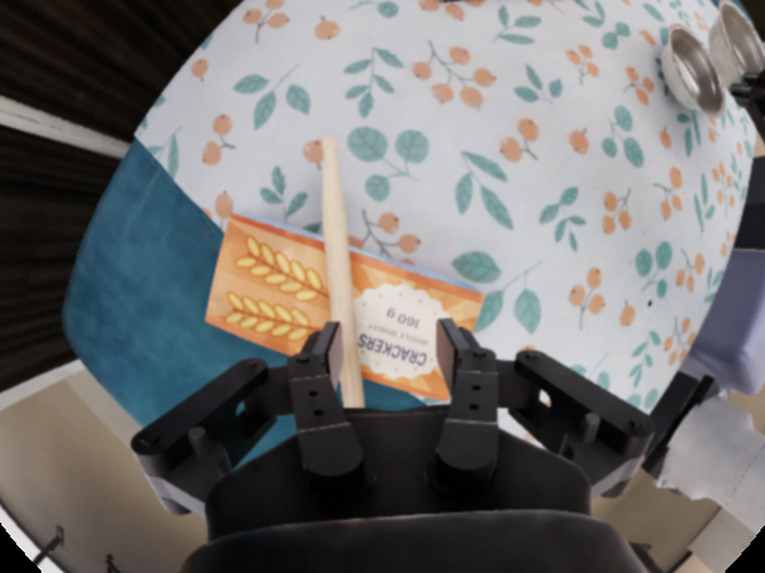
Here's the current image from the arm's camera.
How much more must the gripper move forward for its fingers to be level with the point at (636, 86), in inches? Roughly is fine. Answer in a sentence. Looking down the gripper's axis, the fingertips are behind the point at (636, 86) by 6 in.
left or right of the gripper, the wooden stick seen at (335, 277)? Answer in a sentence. The side of the gripper that the wooden stick seen at (335, 277) is on is the left.
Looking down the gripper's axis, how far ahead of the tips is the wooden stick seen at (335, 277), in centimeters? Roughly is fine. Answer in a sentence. Along where the gripper points, the separation between its tips and the wooden stick seen at (335, 277) is 6 cm.
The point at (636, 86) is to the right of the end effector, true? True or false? True.
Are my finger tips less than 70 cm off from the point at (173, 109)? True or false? True.
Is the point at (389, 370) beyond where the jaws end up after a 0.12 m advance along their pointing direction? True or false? False.
